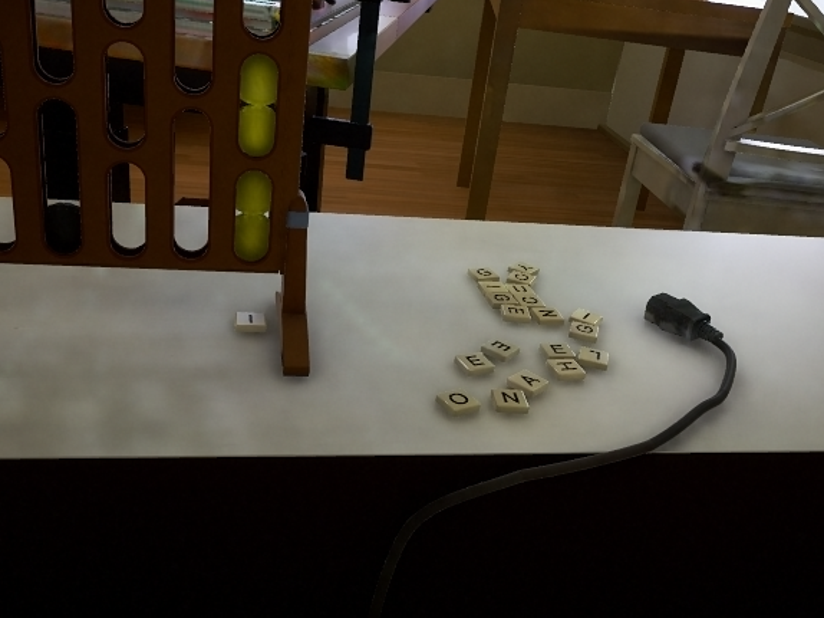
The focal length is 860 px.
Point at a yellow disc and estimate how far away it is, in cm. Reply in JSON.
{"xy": [257, 118], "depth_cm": 47.5}
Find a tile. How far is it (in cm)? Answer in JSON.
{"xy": [530, 381], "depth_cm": 51.4}
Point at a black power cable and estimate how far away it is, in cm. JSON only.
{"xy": [678, 311], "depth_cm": 60.0}
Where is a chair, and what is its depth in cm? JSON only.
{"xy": [755, 181], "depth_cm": 163.1}
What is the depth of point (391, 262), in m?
0.668
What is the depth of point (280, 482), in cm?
43.5
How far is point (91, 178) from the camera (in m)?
0.468
